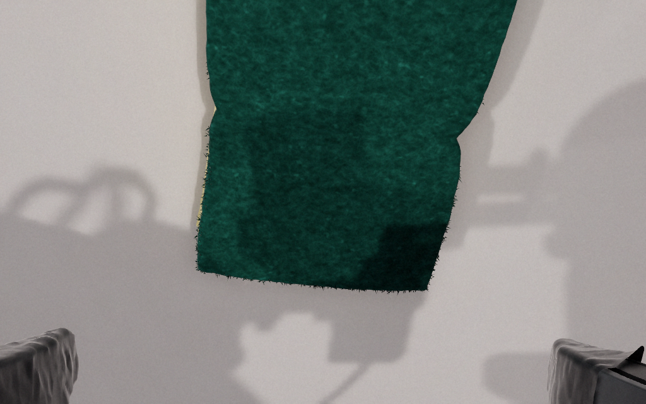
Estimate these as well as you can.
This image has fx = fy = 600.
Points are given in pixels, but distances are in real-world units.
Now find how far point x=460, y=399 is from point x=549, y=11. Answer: 16.0 centimetres.
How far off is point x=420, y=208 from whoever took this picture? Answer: 16.3 centimetres.
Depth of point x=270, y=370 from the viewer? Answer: 23.7 centimetres.
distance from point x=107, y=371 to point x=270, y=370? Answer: 6.3 centimetres.
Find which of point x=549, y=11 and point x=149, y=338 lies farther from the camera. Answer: Point x=149, y=338.
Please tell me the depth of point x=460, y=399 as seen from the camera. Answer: 25.1 centimetres.
